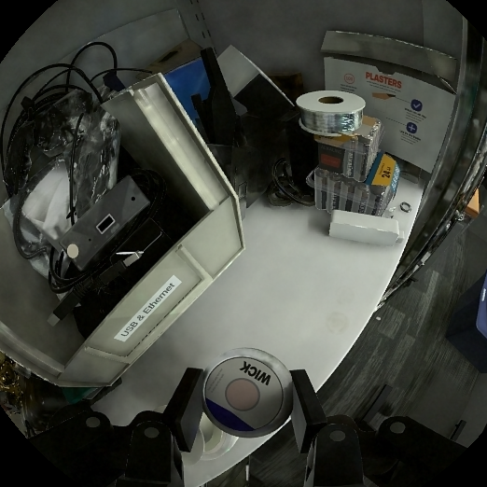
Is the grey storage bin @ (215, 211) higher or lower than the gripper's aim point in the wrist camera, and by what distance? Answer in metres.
up by 0.086 m
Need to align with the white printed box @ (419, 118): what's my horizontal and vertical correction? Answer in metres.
right by 0.175 m and up by 0.191 m
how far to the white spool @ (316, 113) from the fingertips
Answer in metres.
0.179 m
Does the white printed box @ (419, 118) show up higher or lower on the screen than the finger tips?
higher
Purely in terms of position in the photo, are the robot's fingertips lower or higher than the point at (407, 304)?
lower
